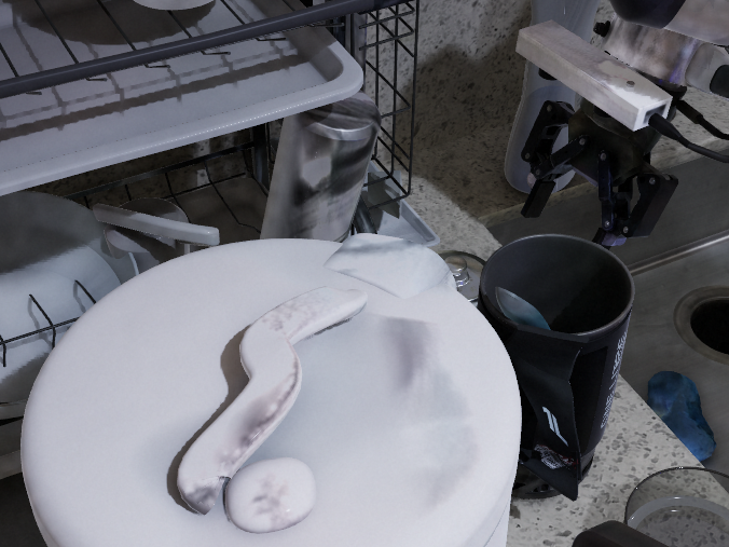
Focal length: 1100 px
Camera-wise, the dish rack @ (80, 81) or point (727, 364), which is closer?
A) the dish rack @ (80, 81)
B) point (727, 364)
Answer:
A)
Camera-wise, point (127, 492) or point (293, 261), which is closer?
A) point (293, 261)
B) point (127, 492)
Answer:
B)
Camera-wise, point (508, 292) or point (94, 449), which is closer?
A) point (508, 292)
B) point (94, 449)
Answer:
B)
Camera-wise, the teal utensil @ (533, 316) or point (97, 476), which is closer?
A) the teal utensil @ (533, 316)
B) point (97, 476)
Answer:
B)
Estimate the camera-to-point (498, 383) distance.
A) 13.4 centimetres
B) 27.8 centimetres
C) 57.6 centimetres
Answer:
C)
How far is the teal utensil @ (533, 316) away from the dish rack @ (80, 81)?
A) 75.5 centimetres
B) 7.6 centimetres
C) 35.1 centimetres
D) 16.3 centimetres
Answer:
C)
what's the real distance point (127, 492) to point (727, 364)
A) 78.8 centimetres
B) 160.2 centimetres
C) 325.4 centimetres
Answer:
A)
